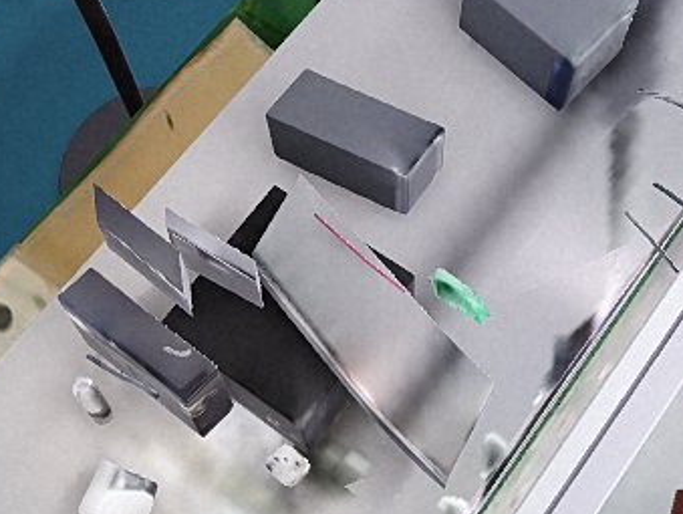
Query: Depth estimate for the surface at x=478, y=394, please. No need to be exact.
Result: approx. 68 cm
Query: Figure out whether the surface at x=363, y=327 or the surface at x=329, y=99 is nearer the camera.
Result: the surface at x=363, y=327
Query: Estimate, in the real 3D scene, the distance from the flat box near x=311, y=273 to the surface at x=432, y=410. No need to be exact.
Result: approx. 14 cm
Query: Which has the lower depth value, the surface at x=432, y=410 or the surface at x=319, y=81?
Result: the surface at x=432, y=410
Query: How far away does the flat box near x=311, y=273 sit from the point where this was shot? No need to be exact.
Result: approx. 72 cm
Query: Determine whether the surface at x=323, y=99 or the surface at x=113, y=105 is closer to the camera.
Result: the surface at x=323, y=99
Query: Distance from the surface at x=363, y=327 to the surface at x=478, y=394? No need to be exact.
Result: approx. 10 cm
